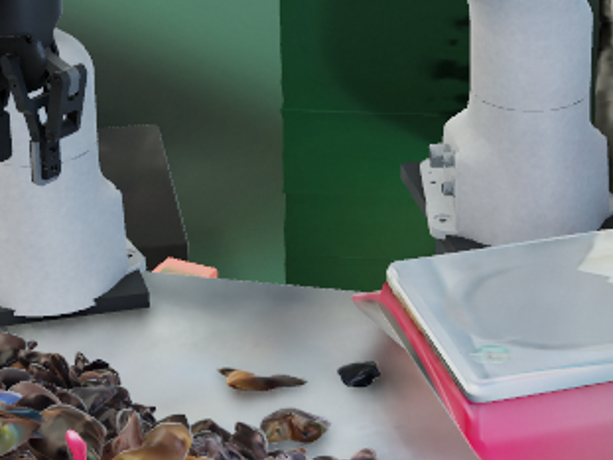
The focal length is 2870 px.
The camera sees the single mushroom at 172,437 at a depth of 2.08 m.
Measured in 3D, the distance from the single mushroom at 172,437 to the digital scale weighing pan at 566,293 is 0.43 m.
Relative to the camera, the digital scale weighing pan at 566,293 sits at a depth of 2.37 m.
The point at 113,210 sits 2.57 m from the camera.
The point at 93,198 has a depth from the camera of 2.55 m.
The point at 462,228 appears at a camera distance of 2.67 m.
